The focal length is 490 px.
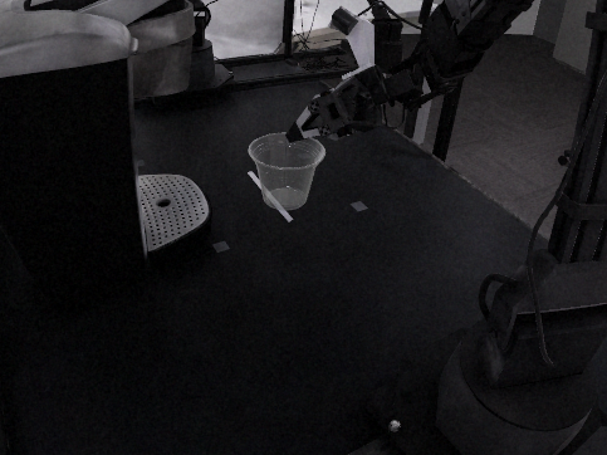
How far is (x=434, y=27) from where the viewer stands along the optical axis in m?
0.47

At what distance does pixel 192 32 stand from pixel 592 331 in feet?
1.58

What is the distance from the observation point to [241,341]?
1.654ft

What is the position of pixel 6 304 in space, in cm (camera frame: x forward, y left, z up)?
(51.7, 36.5, -9.4)

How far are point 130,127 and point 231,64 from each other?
2.683ft

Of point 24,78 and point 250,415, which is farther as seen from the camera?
point 250,415

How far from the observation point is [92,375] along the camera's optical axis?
453 millimetres

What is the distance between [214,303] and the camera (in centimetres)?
54.6

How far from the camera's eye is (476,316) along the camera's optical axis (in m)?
0.54

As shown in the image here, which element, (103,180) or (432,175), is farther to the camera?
(432,175)

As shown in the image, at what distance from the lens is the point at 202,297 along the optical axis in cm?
55.3

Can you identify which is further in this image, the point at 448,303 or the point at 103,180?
the point at 448,303

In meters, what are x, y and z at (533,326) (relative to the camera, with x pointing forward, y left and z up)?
(0.302, -0.156, -0.069)

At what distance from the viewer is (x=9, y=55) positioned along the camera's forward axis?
33.6 centimetres

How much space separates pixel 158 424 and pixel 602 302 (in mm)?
390

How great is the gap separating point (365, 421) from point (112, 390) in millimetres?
248

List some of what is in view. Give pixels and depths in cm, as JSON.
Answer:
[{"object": "clear cup", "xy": [288, 170], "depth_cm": 56.1}, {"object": "perforated tray", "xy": [151, 214], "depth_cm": 62.2}]

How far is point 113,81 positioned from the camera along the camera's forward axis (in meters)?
0.40
